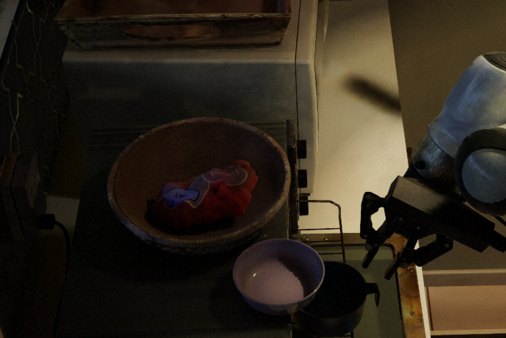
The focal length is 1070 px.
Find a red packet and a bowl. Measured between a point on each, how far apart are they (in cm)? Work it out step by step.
Red packet: pixel (213, 189), depth ~ 144.8 cm
Bowl: pixel (289, 267), depth ~ 141.1 cm
Gap in the image plane ~ 14.6 cm
Depth gap = 144.8 - 141.1 = 3.7 cm
Straight-line distance = sqrt(gap in the image plane**2 + depth gap**2) = sqrt(14.6**2 + 3.7**2) = 15.1 cm
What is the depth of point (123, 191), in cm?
147.2
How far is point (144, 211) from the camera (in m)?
1.471
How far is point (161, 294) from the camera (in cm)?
138.9
